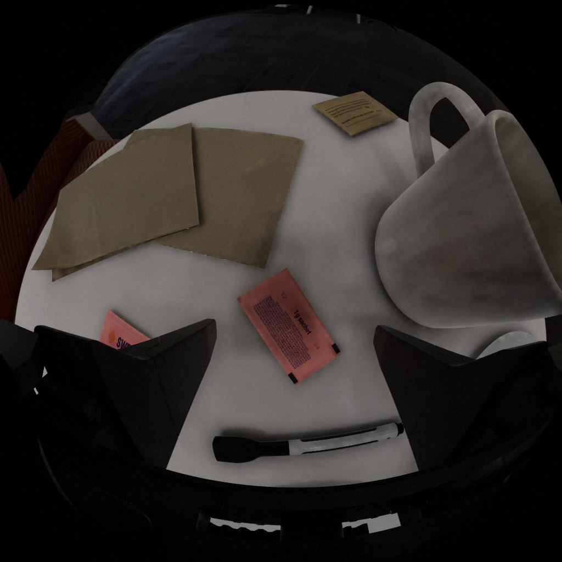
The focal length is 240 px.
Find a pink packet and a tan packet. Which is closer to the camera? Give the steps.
Pink packet: pixel (301, 341), depth ≈ 13.4 cm
Tan packet: pixel (351, 108), depth ≈ 16.1 cm
Compare the depths: 13.4 < 16.1
Closer: pink packet
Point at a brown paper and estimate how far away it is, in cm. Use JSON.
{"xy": [252, 202], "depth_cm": 15.0}
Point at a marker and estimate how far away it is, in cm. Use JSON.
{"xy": [382, 432], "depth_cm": 11.7}
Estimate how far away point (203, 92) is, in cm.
105.8
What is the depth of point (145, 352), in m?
0.061
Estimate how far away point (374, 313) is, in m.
0.139
